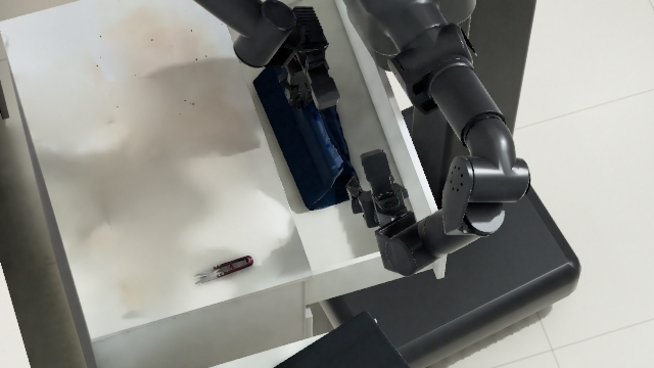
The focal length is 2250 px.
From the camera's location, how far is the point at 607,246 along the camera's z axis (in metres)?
5.46

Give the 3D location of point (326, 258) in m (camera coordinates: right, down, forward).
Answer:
(-0.001, 0.148, 4.491)

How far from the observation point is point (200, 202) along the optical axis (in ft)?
14.25

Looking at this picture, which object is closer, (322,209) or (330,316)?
(322,209)

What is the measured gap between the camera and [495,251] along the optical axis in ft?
17.06

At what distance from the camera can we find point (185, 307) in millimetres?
4246

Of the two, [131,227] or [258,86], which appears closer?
[131,227]

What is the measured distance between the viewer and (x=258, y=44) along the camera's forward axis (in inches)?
165.37

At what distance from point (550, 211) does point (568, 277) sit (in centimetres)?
34.4

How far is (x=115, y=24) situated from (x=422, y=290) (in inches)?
41.96

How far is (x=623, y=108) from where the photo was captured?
5629 mm

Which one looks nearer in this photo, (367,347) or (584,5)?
(367,347)

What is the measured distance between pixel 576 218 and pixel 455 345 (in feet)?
1.77

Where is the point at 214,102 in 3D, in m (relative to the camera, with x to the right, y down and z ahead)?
(-0.223, -0.160, 4.442)

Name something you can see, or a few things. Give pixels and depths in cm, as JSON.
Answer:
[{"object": "dark red thread snips", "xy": [209, 274], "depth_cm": 427.2}]

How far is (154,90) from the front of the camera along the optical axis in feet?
14.61

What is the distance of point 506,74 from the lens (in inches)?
180.82
